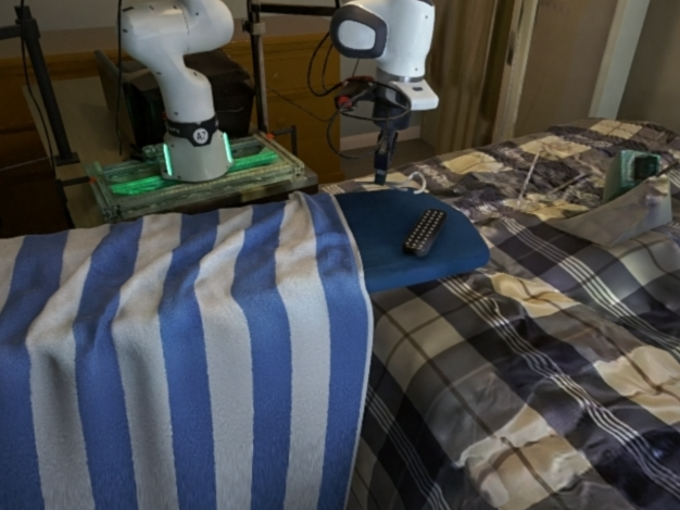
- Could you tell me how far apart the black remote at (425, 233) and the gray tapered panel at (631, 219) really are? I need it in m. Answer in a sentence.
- My estimate is 0.59m.
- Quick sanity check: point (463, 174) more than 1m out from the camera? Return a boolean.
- True
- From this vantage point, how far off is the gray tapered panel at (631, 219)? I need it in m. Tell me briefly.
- Somewhere near 1.25m.
